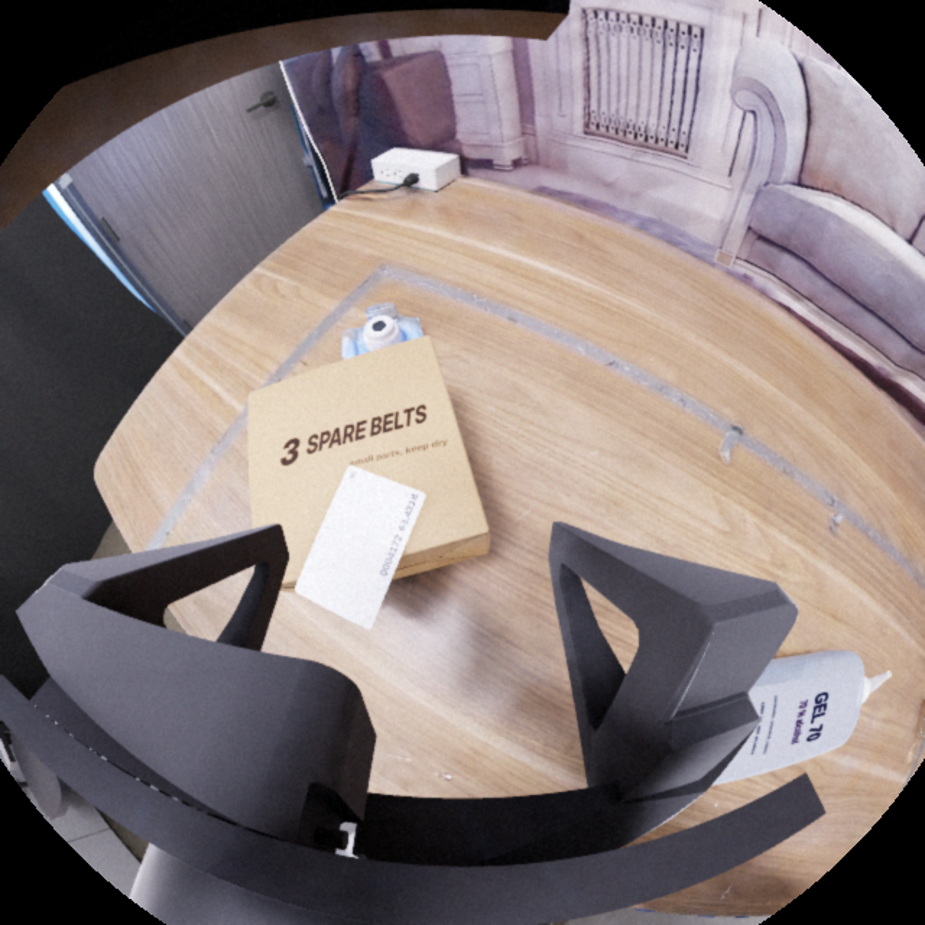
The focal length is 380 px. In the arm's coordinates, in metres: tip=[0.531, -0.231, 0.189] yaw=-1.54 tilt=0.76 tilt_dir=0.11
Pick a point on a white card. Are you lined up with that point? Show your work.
White card: at (333, 581)
Spot straight below the gripper: (457, 581)
Gap right in the image ≈ -0.066 m
Gap up in the image ≈ -0.008 m
Image right, in the arm's axes = (cos(yaw), sin(yaw)) = (cos(-1.54), sin(-1.54)) = (0.031, -1.000)
Image up, in the arm's axes = (-sin(yaw), cos(yaw)) = (1.000, 0.031)
Move = gap right * image right + gap up * image up = -0.066 * (0.031, -1.000) + (-0.008) * (1.000, 0.031) = (-0.010, 0.066) m
Target = tip + move = (0.531, -0.231) + (-0.010, 0.066) = (0.521, -0.165) m
Distance to move = sqrt((-0.010)^2 + 0.066^2) = 0.067 m
Lined up (within 0.02 m)? 0.067 >= 0.02, so no
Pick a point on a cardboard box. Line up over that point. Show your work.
Cardboard box: at (379, 435)
Spot straight below the gripper: (457, 581)
Gap right in the image ≈ -0.044 m
Gap up in the image ≈ 0.085 m
Image right, in the arm's axes = (cos(yaw), sin(yaw)) = (cos(-1.54), sin(-1.54)) = (0.031, -1.000)
Image up, in the arm's axes = (-sin(yaw), cos(yaw)) = (1.000, 0.031)
Move = gap right * image right + gap up * image up = -0.044 * (0.031, -1.000) + 0.085 * (1.000, 0.031) = (0.084, 0.047) m
Target = tip + move = (0.531, -0.231) + (0.084, 0.047) = (0.615, -0.184) m
Distance to move = sqrt(0.084^2 + 0.047^2) = 0.096 m
Already lined up (within 0.02 m)? 0.096 >= 0.02, so no
